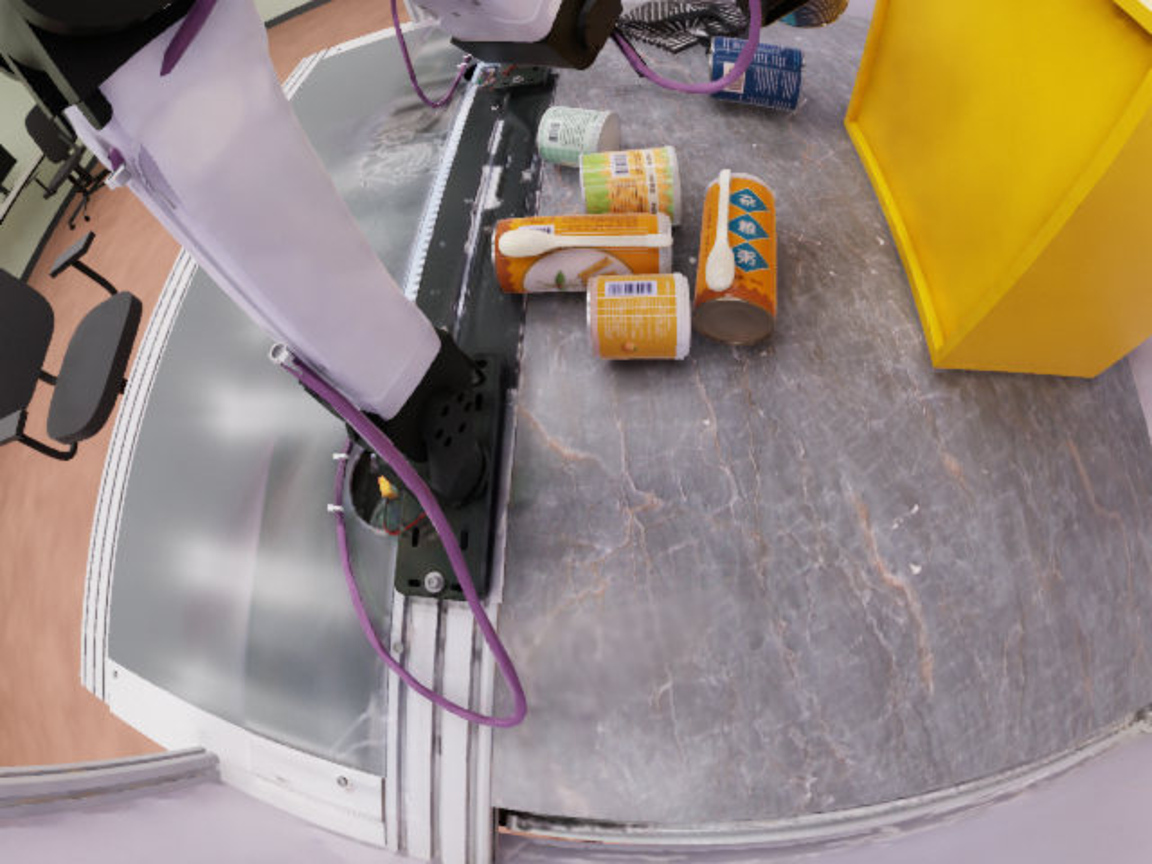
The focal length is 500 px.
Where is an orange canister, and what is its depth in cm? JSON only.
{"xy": [540, 247], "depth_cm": 37.4}
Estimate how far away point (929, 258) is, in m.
0.368
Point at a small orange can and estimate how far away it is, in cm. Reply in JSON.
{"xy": [627, 308], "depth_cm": 35.4}
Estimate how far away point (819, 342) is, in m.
0.392
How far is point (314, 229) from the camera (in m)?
0.153
